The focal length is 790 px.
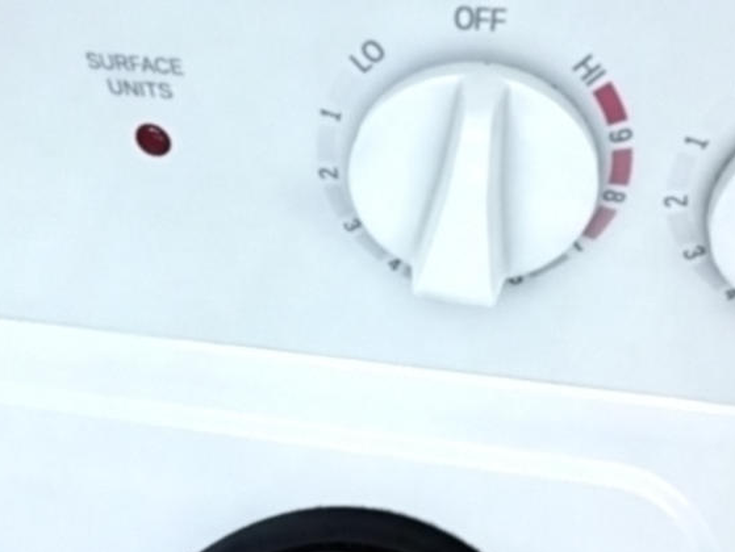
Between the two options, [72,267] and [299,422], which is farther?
[299,422]

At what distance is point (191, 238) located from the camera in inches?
7.79

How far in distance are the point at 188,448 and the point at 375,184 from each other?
0.209 metres

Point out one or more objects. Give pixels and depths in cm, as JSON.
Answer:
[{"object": "stove knob", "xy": [491, 154], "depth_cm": 14.2}]

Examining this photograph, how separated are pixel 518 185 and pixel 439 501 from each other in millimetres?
191

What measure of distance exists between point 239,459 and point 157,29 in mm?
211

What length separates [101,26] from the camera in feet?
0.537

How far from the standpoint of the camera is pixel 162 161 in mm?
184

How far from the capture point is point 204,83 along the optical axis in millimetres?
168

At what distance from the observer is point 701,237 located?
16.9 cm

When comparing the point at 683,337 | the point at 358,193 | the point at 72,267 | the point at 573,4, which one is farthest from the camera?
the point at 72,267

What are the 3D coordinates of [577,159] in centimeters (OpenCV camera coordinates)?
(4.0, -2.2, 15.3)

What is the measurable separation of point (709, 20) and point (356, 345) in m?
0.114

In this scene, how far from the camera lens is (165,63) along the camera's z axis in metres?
0.167

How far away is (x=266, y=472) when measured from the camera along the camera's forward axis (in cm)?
32.6

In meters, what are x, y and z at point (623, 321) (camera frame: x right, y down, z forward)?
(0.062, 0.011, 0.189)

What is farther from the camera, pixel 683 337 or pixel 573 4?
pixel 683 337

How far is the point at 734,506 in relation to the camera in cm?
29.7
